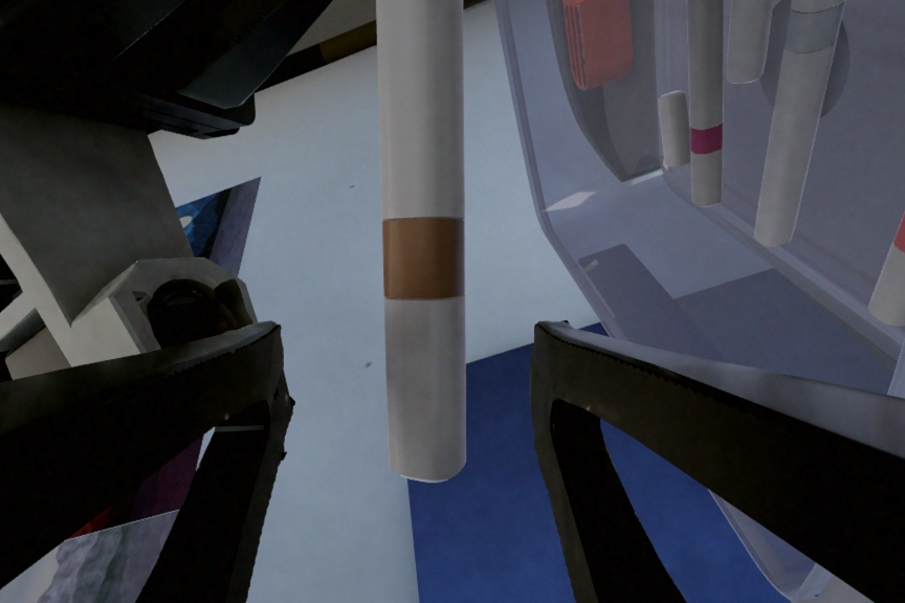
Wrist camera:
The spot at pixel (195, 260) within 0.1 m of the fingers' ends? Yes
Is the spot at pixel (252, 73) beyond where the jaws end up after a 0.038 m advance along their pointing direction? Yes
How far is the spot at pixel (252, 73) laterally from where the fingertips are? Roughly is fine. 0.03 m to the left
Is the pointing axis of your fingers within 0.03 m of the spot at pixel (95, 13)? No
Is it an upward or downward move in the gripper's image to point at the spot at pixel (252, 73)? Up
